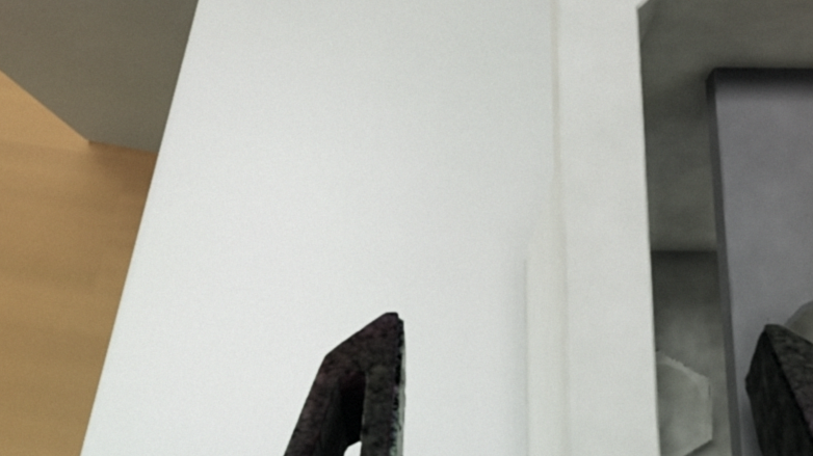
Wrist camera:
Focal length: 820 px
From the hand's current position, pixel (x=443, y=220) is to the left.
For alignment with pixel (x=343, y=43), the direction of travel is left.
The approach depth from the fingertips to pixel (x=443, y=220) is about 12.6 cm.
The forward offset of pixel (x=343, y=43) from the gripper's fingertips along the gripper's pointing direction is 17.4 cm.
